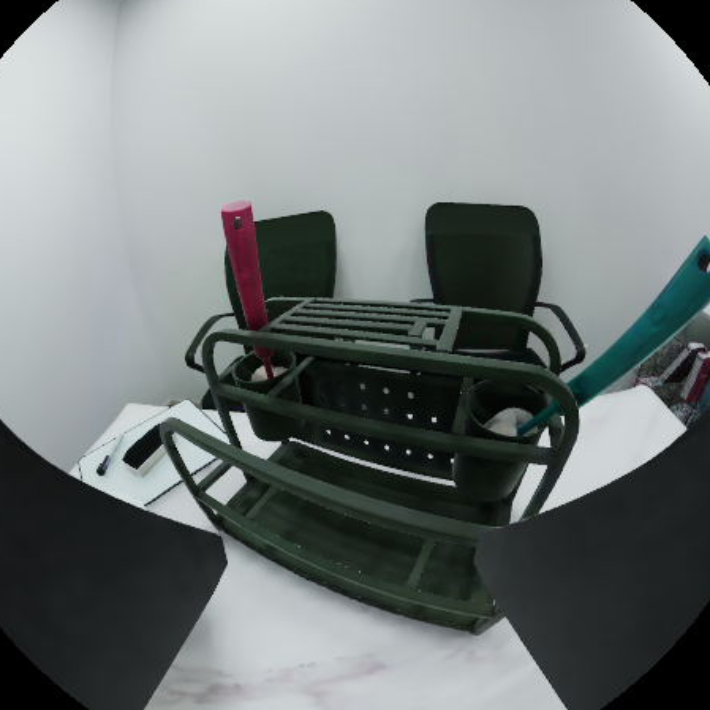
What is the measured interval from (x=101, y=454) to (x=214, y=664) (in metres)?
0.46

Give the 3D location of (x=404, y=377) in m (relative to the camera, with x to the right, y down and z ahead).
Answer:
(0.049, 0.022, 0.306)

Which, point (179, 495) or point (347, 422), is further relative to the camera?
point (179, 495)

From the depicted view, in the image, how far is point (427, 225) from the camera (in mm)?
1045

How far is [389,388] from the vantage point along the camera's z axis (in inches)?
12.57

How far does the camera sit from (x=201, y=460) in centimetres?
44.9

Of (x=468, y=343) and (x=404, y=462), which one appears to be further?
(x=468, y=343)

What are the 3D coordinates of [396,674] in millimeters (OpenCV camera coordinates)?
(43, 305, 178)

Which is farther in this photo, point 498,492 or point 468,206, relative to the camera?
point 468,206

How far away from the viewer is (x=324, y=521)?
34.7cm

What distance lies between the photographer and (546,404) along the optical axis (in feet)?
0.72

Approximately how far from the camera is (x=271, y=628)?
22.6cm

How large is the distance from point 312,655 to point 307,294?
3.562 ft

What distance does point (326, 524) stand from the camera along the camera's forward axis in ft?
1.12

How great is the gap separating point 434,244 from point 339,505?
1059 mm

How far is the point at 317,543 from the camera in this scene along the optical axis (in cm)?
31.8

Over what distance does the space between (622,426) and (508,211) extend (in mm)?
907
